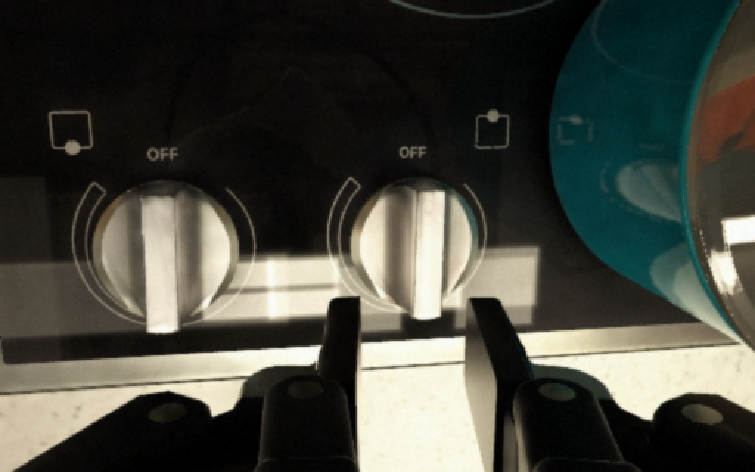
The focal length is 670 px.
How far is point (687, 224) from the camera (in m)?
0.141
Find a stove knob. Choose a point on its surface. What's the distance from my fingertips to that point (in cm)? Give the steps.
Where the fingertips would meet: at (414, 341), depth ≈ 14.4 cm
Stove knob: at (432, 235), depth ≈ 19.5 cm
Ahead = object depth - fingertip depth = 19.5 - 14.4 = 5.1 cm
Right of the fingertips ≈ 0.8 cm
Down from the fingertips ≈ -2.3 cm
Distance = sqrt(ahead^2 + right^2 + down^2) = sqrt(5.1^2 + 0.8^2 + (-2.3)^2) = 5.7 cm
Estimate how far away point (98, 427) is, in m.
0.089
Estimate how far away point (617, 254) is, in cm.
18.8
